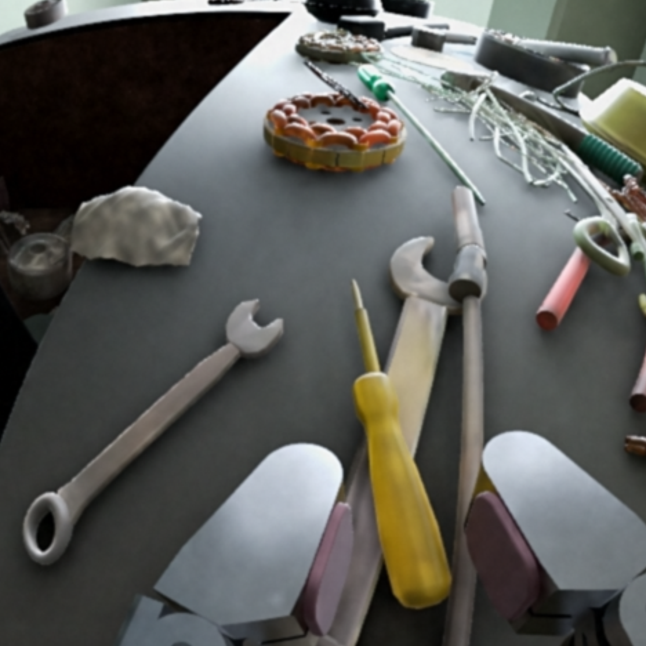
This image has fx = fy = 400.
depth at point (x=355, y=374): 16.2 cm.
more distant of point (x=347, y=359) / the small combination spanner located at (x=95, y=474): Point (x=347, y=359).
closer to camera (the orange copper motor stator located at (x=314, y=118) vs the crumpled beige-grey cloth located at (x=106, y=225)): The crumpled beige-grey cloth.
